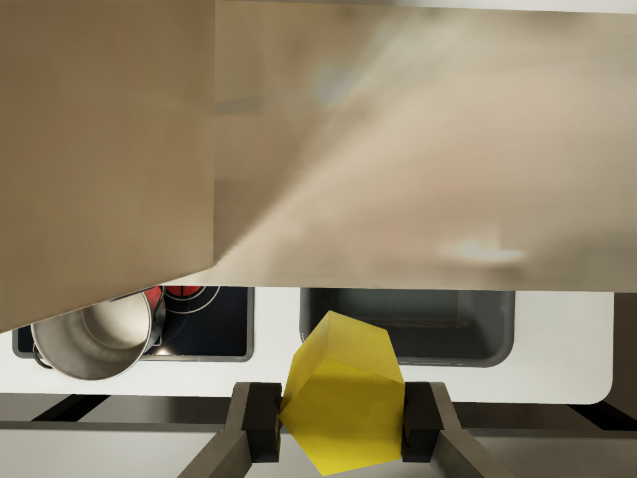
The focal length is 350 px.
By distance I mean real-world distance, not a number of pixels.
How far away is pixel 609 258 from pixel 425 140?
0.08 m

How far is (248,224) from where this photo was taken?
13.2 centimetres

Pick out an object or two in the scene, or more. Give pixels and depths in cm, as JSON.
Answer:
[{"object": "yellow block", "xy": [355, 424], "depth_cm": 10.5}]

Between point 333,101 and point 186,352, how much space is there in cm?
35.6

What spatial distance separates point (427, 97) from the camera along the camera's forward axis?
5.17 inches

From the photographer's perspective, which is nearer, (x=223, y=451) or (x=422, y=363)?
(x=223, y=451)

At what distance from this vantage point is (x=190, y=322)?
39.5 cm

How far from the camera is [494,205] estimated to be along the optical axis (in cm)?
13.2

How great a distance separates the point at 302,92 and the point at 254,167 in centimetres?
3.4

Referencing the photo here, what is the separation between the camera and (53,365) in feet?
1.13

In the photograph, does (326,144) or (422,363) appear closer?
(326,144)

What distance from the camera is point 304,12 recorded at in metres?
0.13

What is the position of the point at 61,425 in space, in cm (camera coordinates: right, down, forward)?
(-39.4, 28.6, 53.1)

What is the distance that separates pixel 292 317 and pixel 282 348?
38 millimetres

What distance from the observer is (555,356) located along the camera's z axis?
396 millimetres

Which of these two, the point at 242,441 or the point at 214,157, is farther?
the point at 214,157

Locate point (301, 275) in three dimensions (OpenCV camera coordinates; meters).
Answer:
(-0.007, 0.014, 0.132)

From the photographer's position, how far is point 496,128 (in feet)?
0.43
